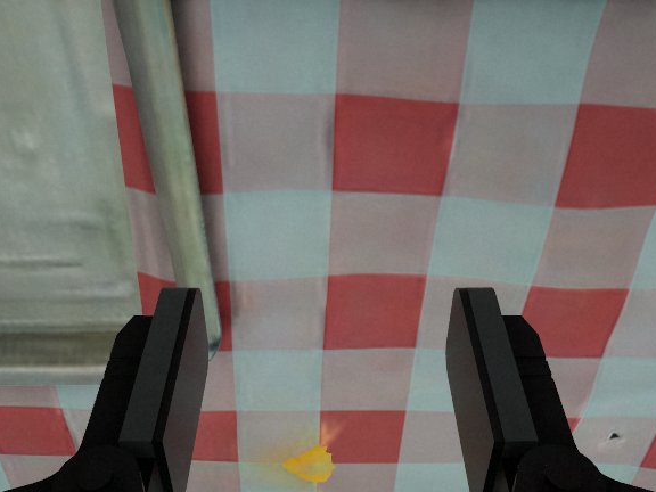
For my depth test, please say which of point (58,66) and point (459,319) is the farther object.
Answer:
point (58,66)
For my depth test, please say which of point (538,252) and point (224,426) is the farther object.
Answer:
point (224,426)
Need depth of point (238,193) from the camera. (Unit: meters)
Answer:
about 0.266 m
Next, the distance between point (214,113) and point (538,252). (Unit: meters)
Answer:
about 0.131 m
